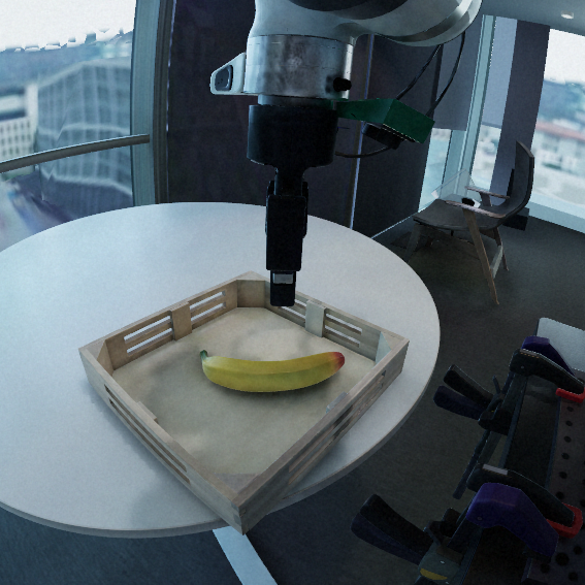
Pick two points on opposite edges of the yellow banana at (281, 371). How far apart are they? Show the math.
Actual size ≈ 15.8 cm
Edges: (203, 370), (335, 372)
Apparent size = √((335 - 203)² + (372 - 370)²) = 132 px
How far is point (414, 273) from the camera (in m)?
0.80
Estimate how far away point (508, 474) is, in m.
0.25
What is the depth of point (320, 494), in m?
1.09
